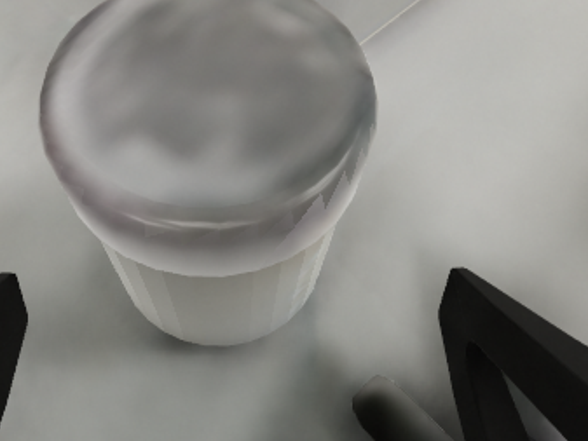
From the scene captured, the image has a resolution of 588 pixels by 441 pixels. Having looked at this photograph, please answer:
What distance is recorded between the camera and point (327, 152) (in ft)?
0.30

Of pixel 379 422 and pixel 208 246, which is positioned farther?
pixel 379 422

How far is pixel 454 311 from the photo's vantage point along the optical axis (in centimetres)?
11.3

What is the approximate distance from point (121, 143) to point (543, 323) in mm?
73

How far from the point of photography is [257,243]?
85 mm

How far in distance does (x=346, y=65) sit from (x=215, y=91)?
0.081 ft

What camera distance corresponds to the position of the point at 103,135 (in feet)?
0.29

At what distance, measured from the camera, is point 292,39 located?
101mm

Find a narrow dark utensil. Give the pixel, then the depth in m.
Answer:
(379, 408), 0.136 m

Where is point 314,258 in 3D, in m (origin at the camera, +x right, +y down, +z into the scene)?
(0.004, 0.008, 0.118)

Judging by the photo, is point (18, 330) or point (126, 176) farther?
point (18, 330)

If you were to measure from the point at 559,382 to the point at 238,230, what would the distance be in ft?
0.16

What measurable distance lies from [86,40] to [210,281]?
0.05 metres

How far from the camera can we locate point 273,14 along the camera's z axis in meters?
0.10

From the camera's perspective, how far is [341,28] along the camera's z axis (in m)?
0.10

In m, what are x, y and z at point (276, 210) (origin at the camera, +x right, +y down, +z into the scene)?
(-0.003, -0.002, 0.084)

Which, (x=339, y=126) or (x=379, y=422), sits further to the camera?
(x=379, y=422)

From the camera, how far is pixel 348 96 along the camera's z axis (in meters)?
0.10
